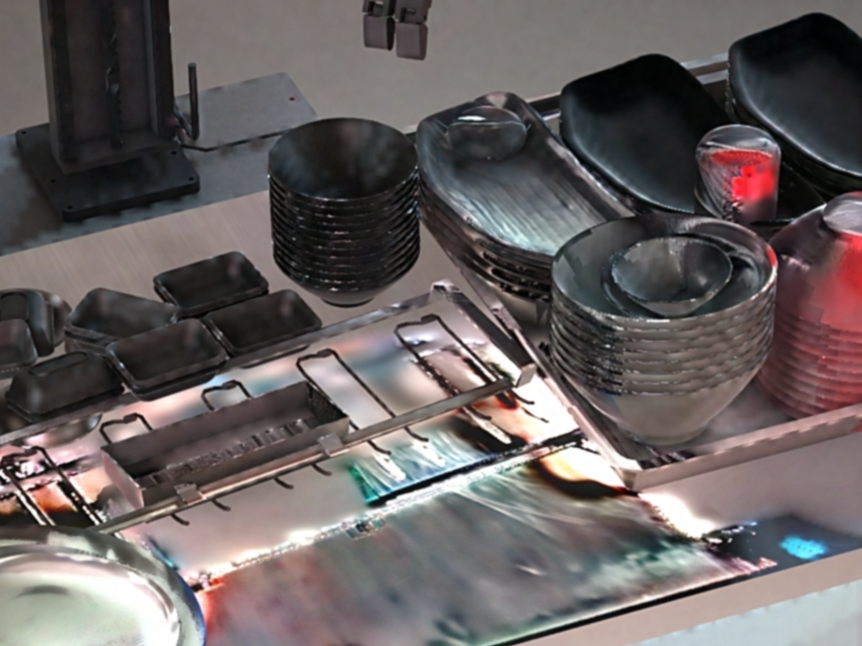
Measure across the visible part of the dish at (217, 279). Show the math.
Physical size ≈ 9.3 cm
Edges: (165, 297), (257, 269)
Size in pixels = √((257 - 165)² + (297 - 269)²) = 96 px
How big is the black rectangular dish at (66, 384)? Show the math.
Physical size ≈ 9.3 cm
Edges: (8, 399), (107, 364)
Size in pixels = √((107 - 8)² + (399 - 364)²) = 105 px
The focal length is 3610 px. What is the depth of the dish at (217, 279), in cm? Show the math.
Depth = focal length × physical size / size in pixels = 3610 × 9.3 / 96 = 349.7 cm
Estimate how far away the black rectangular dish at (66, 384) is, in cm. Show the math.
Depth = focal length × physical size / size in pixels = 3610 × 9.3 / 105 = 319.7 cm
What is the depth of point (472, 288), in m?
3.286
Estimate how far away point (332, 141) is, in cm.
331.0
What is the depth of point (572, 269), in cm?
313.1
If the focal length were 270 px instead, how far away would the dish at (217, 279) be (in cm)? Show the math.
Depth = focal length × physical size / size in pixels = 270 × 9.3 / 96 = 26.2 cm
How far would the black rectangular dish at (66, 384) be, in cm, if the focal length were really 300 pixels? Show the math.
Depth = focal length × physical size / size in pixels = 300 × 9.3 / 105 = 26.6 cm
